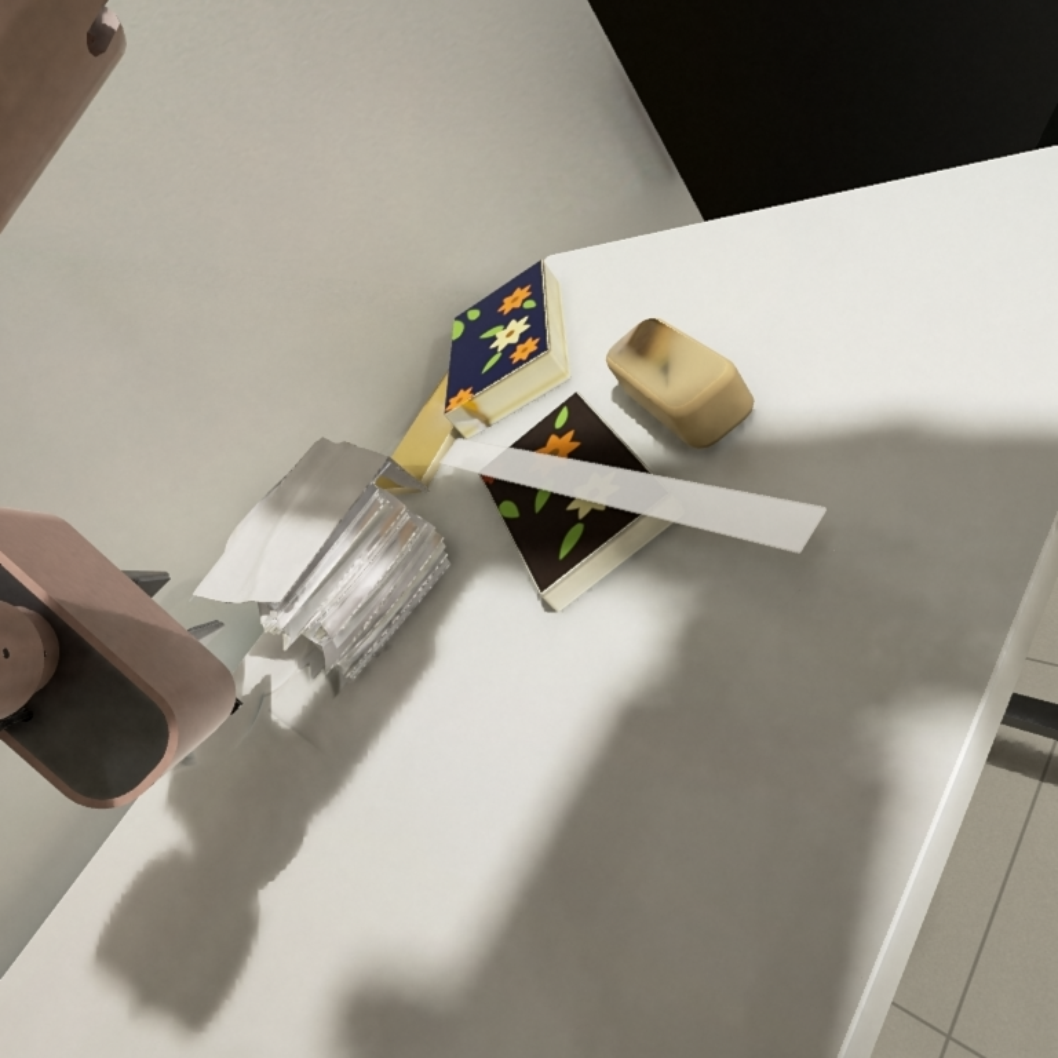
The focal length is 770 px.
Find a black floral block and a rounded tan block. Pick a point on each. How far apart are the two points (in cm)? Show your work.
Black floral block: pixel (555, 537), depth ≈ 43.9 cm
Rounded tan block: pixel (678, 383), depth ≈ 43.2 cm
Gap across the image ≈ 11.1 cm
Depth gap = 43.9 - 43.2 = 0.7 cm
Straight-line distance = sqrt(gap across the image^2 + depth gap^2) = sqrt(11.1^2 + 0.7^2) = 11.1 cm
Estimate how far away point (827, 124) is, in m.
1.09
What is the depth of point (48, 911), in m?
0.58
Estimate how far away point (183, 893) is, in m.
0.47
